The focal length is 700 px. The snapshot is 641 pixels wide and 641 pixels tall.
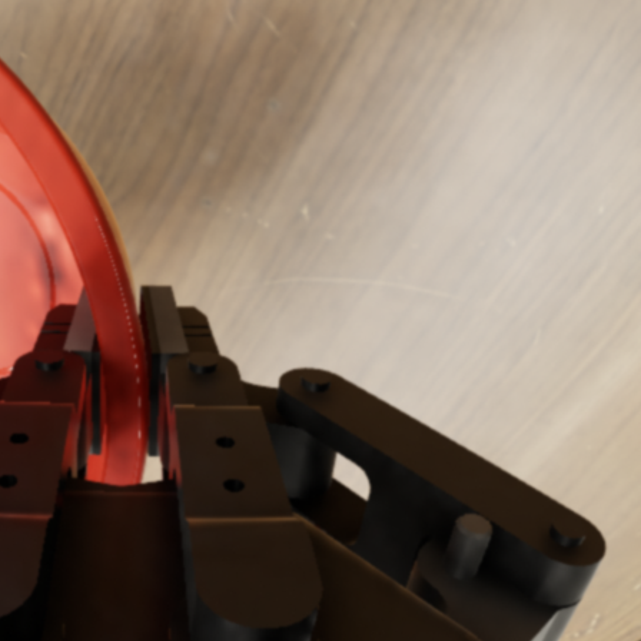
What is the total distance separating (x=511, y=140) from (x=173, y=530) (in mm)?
188

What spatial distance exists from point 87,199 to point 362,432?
0.057 m

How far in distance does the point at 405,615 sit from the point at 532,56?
19.4cm

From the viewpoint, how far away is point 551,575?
82 millimetres

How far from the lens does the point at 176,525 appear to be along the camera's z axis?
0.079 m

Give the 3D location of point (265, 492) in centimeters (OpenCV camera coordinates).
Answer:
(-0.6, 2.0, 7.8)

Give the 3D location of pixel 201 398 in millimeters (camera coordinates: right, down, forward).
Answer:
(-18, 12, 105)

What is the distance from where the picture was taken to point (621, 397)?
24.9cm

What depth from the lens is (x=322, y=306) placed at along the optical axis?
26.3 cm

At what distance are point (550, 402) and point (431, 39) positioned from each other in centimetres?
13.6

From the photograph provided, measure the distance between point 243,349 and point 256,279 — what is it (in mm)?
31

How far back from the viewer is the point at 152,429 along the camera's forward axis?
0.411 feet

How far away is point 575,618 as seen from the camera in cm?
28.9

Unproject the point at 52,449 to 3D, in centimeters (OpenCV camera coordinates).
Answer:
(-3.2, 1.6, 7.9)

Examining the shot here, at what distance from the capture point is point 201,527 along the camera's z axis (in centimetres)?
6.7

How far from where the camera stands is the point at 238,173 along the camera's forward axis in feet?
0.820

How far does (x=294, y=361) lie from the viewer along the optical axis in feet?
0.898
